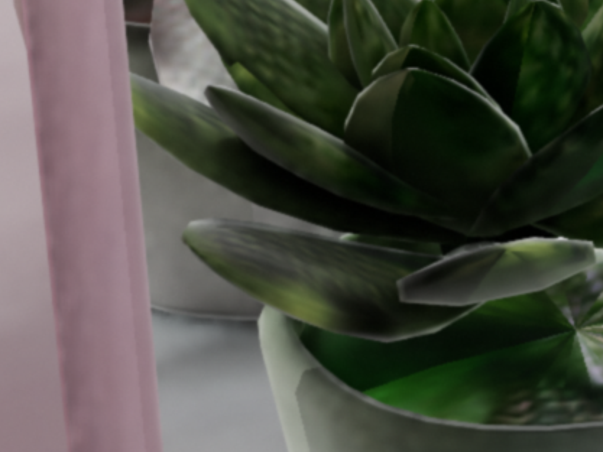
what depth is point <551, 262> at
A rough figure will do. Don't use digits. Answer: Thirty-four centimetres.
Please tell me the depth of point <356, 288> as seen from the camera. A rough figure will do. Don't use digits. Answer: Thirty-five centimetres.
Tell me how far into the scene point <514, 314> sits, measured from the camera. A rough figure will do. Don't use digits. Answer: Thirty-nine centimetres.
